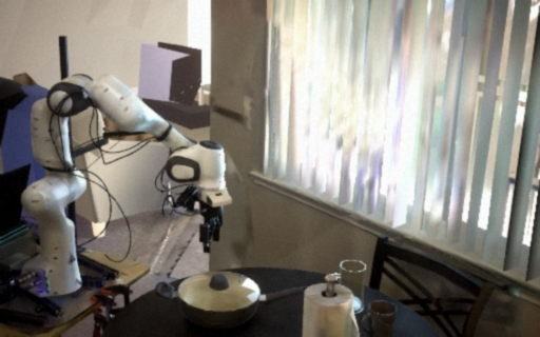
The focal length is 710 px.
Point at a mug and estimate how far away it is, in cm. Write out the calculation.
Position in the image: (380, 311)
Endpoints: (360, 318), (395, 318)
Size in pixels = 395 − 360 = 35 px
Actual size ≈ 10.6 cm
Distance from the camera = focal length × actual size ÷ size in pixels = 710 × 10.6 ÷ 35 = 215.0 cm
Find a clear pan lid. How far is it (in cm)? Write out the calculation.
Position in the image: (232, 296)
Endpoints: (177, 291), (260, 291)
Size in pixels = 260 − 177 = 83 px
Actual size ≈ 26.9 cm
Distance from the camera = focal length × actual size ÷ size in pixels = 710 × 26.9 ÷ 83 = 230.1 cm
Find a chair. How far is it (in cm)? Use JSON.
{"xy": [386, 248], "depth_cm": 261.4}
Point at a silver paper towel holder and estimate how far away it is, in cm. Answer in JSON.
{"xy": [330, 293], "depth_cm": 186.2}
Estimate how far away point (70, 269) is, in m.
2.31
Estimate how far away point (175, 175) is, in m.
2.15
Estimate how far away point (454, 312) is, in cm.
244.6
